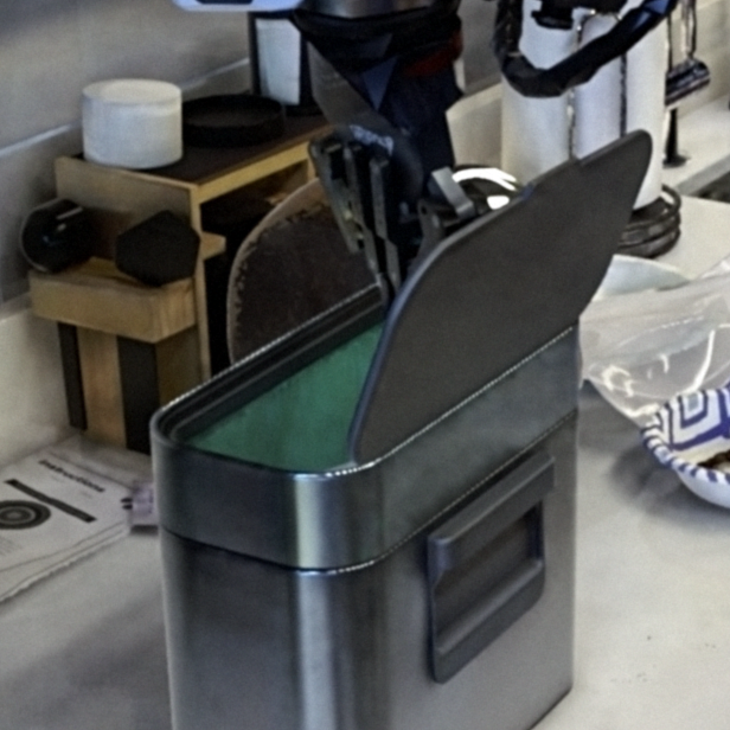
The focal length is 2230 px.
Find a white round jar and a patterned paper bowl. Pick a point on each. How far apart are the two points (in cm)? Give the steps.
White round jar: pixel (119, 122), depth ≈ 141.4 cm
Patterned paper bowl: pixel (689, 440), depth ≈ 146.2 cm
Offset in the image plane ≈ 42.0 cm
Depth offset = 146.2 − 141.4 = 4.8 cm
Straight-line distance = √(offset in the image plane² + depth offset²) = √(42.0² + 4.8²) = 42.3 cm
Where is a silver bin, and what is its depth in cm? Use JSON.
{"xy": [414, 653], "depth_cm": 103.6}
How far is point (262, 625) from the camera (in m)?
1.01
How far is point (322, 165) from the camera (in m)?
1.08
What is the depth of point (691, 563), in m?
1.33
